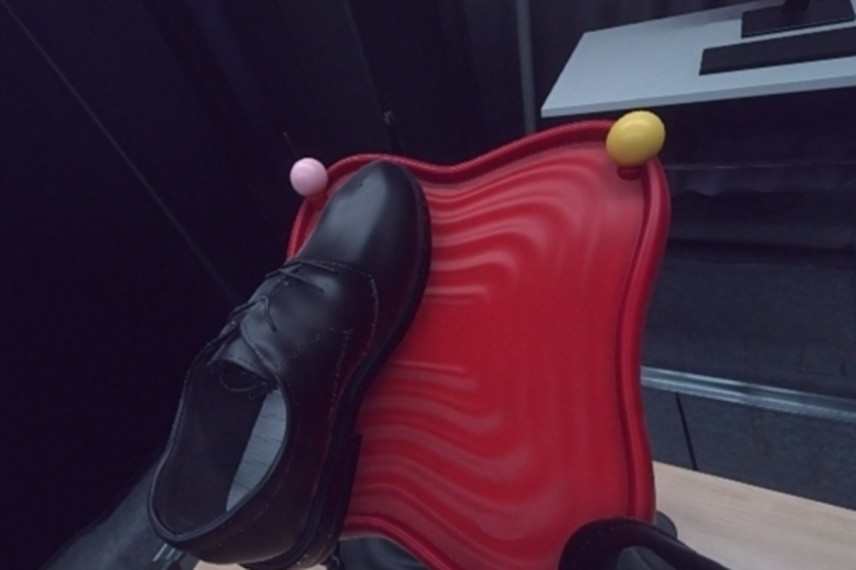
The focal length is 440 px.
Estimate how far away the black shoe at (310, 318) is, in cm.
26.6
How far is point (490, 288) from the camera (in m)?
0.294
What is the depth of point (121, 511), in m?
1.638
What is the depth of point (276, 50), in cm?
139.4
